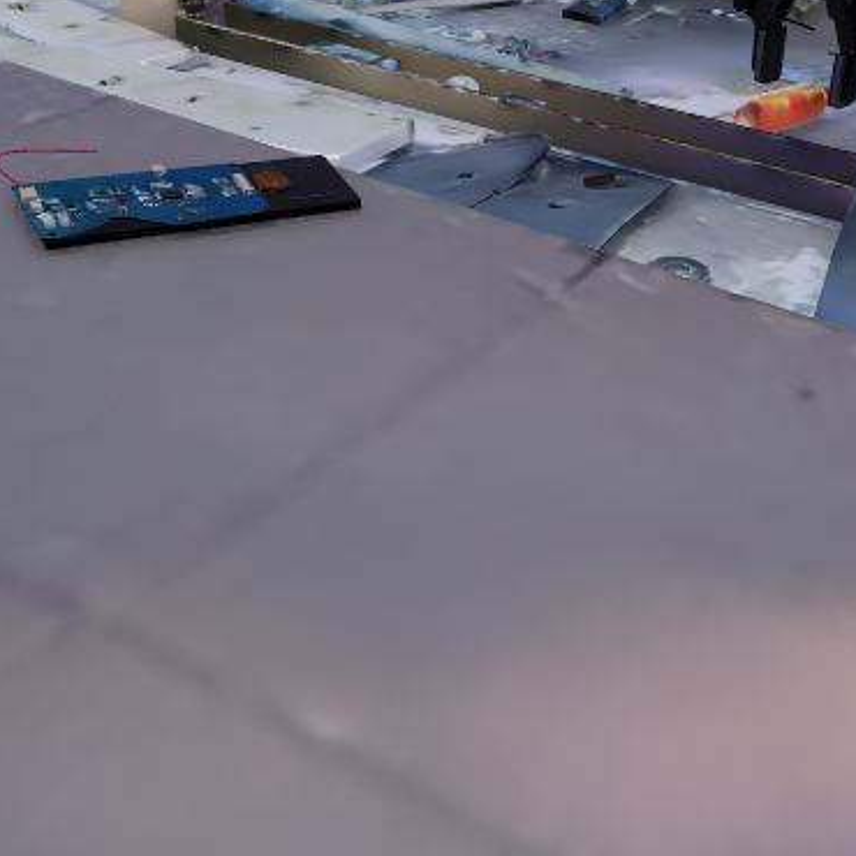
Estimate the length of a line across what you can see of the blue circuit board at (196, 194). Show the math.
True size ≈ 14.1 cm
Endpoints: (28, 217), (341, 175)
Size in the image = √((341 − 28)² + (217 − 175)²) = 316 px
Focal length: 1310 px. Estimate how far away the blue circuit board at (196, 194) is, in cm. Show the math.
Distance = focal length × true size / size in the image = 1310 × 14.1 / 316 = 58.5 cm
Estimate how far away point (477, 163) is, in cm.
79.6
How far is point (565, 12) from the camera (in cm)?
109.3
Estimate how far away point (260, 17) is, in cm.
99.1
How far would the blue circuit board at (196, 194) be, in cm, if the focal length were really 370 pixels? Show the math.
Distance = focal length × true size / size in the image = 370 × 14.1 / 316 = 16.5 cm
